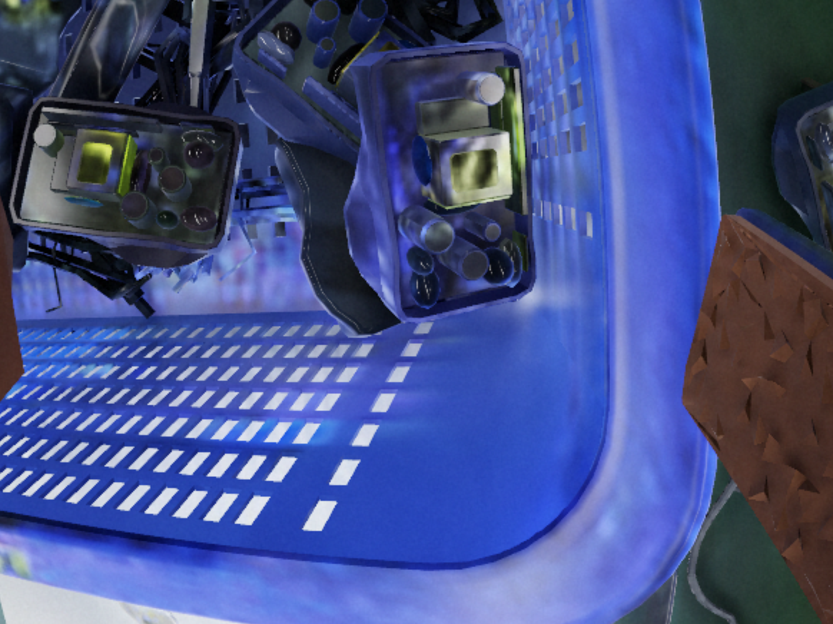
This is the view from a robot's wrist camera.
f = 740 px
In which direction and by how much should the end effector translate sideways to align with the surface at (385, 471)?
right: 0.006 metres
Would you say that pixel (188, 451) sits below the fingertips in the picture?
yes
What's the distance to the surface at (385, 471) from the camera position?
0.178 metres
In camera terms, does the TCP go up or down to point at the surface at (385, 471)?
down
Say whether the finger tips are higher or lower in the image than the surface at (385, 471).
higher
